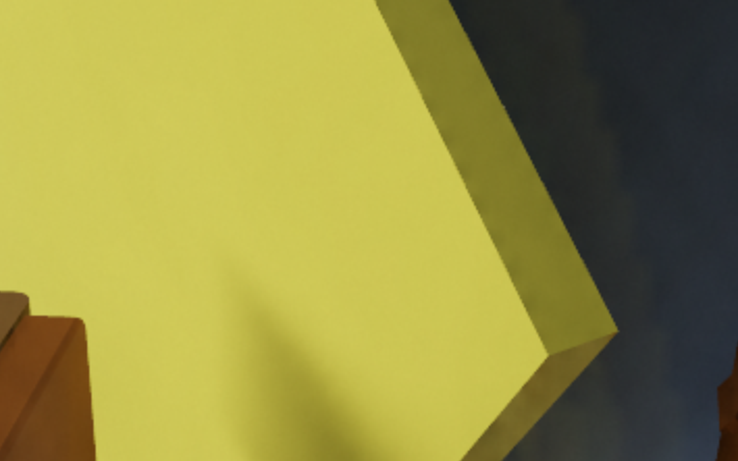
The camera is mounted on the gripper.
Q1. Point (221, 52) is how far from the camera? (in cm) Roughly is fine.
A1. Point (221, 52) sits about 7 centimetres away.

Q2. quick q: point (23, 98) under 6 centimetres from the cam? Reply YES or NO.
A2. NO

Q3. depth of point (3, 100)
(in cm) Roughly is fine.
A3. The camera is 11 centimetres from point (3, 100).

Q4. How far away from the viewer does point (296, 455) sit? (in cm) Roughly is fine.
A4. 7 centimetres, roughly.

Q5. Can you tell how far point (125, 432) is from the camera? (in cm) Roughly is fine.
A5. About 10 centimetres.

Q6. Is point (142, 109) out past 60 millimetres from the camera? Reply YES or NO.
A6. YES

